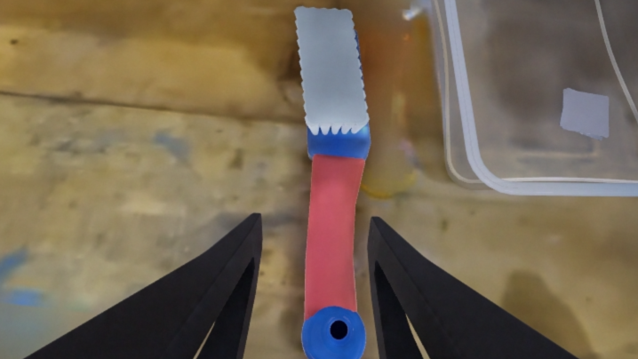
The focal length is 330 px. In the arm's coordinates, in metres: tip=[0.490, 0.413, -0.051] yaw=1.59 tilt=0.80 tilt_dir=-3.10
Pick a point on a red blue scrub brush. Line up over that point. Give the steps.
Red blue scrub brush: at (340, 108)
Where the gripper would land: (316, 233)
Error right in the image ≈ 0.008 m
Error up in the image ≈ 0.049 m
Image right, in the arm's axes = (cos(yaw), sin(yaw)) = (cos(1.59), sin(1.59)) = (-0.019, 1.000)
Image up, in the arm's axes = (-sin(yaw), cos(yaw)) = (-1.000, -0.019)
Move = error right · image right + error up · image up = 0.008 · (-0.019, 1.000) + 0.049 · (-1.000, -0.019) = (-0.049, 0.007) m
Target = tip + move = (0.490, 0.413) + (-0.049, 0.007) = (0.441, 0.420) m
Distance to move = √((-0.049)² + 0.007²) = 0.049 m
Lined up before moving (within 0.02 m)? 0.049 ≥ 0.02, so no
